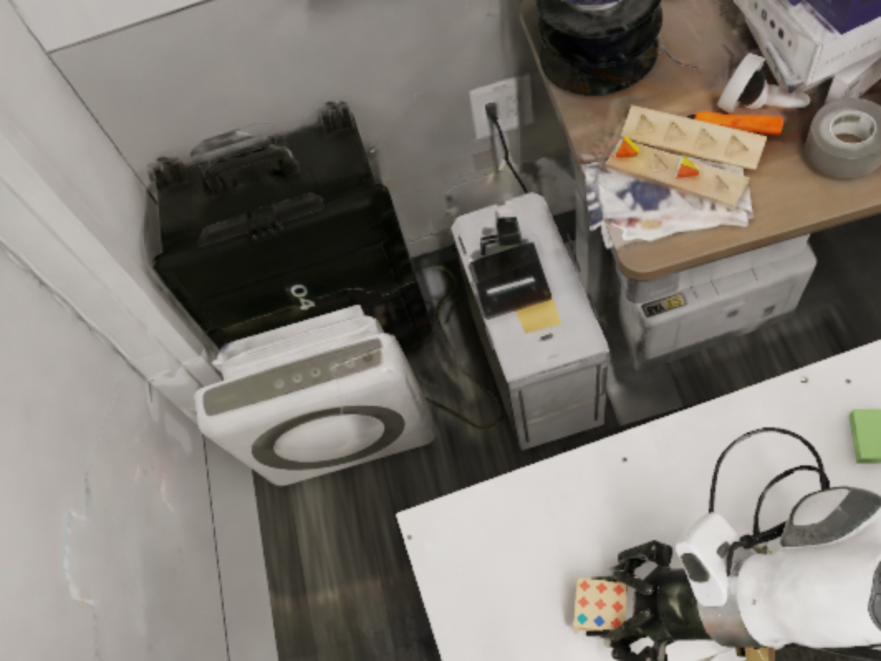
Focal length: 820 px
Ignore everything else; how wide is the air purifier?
43.7 cm
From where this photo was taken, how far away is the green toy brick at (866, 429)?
100.2 cm
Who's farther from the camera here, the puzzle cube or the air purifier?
the air purifier
